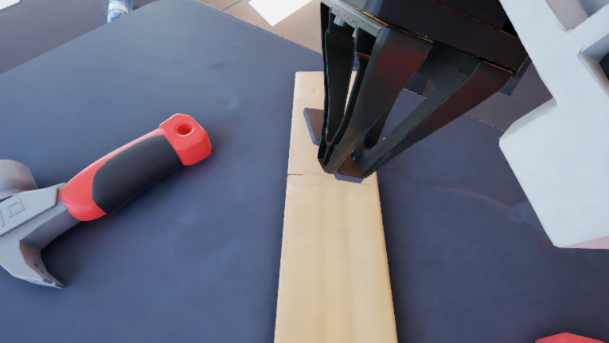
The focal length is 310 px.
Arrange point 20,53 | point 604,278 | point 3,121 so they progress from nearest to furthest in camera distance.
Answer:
1. point 604,278
2. point 3,121
3. point 20,53

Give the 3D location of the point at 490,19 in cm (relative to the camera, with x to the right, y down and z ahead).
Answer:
(5.8, -4.7, 9.7)

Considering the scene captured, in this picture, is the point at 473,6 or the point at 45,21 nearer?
the point at 473,6

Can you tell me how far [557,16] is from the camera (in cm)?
5.9

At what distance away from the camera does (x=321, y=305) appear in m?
0.17

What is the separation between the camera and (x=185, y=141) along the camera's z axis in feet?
0.76

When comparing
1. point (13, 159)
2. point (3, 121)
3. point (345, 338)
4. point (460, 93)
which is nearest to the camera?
point (460, 93)

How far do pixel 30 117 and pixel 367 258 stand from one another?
0.32 m

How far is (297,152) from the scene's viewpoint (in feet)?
0.75

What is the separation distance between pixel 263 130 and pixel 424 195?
0.14 meters

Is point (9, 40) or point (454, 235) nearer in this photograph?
point (454, 235)

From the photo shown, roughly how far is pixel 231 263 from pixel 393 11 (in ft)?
0.55

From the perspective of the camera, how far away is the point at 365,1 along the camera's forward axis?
3.45 inches

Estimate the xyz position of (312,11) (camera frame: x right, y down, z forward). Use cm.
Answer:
(4.5, -92.1, 178.8)

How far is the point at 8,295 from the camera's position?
0.627 ft

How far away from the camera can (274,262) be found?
19.8cm

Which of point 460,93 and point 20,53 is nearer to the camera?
point 460,93

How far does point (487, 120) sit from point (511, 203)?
0.49 meters

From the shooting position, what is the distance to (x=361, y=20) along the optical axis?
0.342 feet

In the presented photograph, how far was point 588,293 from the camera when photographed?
182mm

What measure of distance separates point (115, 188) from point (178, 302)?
8.9 centimetres

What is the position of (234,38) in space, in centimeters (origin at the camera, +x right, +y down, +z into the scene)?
(-8.0, -15.1, 35.2)

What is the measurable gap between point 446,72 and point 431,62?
0.01 m
